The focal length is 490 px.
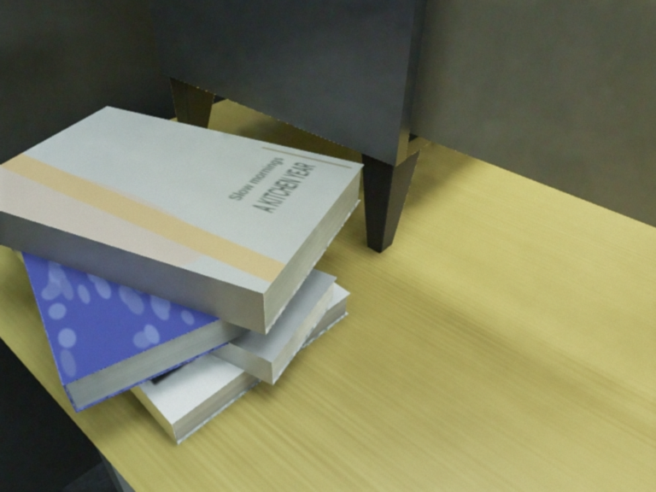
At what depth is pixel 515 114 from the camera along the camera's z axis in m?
0.31

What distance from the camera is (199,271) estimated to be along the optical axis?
26.3 centimetres

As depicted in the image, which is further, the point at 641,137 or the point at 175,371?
the point at 175,371

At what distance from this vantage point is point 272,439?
293 mm

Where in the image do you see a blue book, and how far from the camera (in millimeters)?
(121, 332), 268 millimeters

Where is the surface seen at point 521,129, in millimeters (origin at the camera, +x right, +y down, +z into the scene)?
(121, -73, 308)

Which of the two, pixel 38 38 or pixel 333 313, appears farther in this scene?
pixel 38 38

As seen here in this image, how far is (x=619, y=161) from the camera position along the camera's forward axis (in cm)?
27.9

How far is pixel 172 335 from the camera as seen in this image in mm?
268

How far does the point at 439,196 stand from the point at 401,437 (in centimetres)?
28.1

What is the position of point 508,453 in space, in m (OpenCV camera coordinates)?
(0.107, 0.123, 0.292)

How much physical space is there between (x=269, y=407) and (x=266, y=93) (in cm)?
24.9

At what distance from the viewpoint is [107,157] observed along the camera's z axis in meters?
0.35

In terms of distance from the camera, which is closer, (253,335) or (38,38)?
(253,335)

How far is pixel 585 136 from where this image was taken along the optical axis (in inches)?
11.21

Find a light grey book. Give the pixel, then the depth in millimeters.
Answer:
[149,189], 324 millimeters

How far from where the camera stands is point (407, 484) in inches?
10.82

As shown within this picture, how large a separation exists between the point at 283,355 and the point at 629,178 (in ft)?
0.74

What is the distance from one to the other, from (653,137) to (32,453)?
95.9 centimetres
